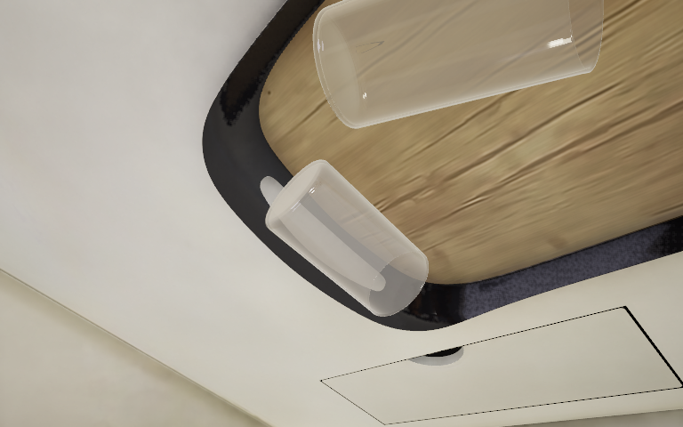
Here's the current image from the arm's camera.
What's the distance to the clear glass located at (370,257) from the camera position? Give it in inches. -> It's roughly 10.7in from the lens.
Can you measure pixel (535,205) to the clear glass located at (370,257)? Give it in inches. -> The distance is about 5.0in.
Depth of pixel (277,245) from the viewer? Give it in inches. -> Depth: 12.4in.
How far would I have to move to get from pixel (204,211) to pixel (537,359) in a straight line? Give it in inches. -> Estimated: 15.2in.
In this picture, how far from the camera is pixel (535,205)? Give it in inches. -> It's 11.0in away.
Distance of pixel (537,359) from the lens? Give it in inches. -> The camera is 16.3in from pixel (537,359).
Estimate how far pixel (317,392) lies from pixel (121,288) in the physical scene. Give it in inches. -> About 12.8in, straight-line.
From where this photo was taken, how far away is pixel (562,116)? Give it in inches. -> It's about 9.2in away.
